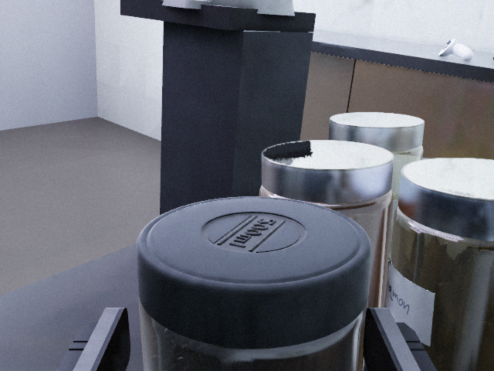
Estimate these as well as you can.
If I want the fingers aimed exactly at point (x=302, y=219), how do I shift them without going forward?
Centering the claw on point (x=302, y=219) means moving it 2.3 cm to the right and 3.0 cm up.
what sideways move puts the gripper in line with point (x=221, y=10)?
Lining my fingers up with point (x=221, y=10) takes a sideways move of 2.9 cm to the left.
How far is point (x=421, y=195) from the end effector fingertips?
The straight-line distance between the gripper tips and point (x=421, y=195) is 10.2 cm.
in my own camera frame should I move up or down so I'm pointing straight at point (x=221, y=10)
To face point (x=221, y=10) head-on, the arm should shift in its camera frame up.
Say the depth of point (x=221, y=10).
The scene depth at point (x=221, y=10) is 53.1 cm.
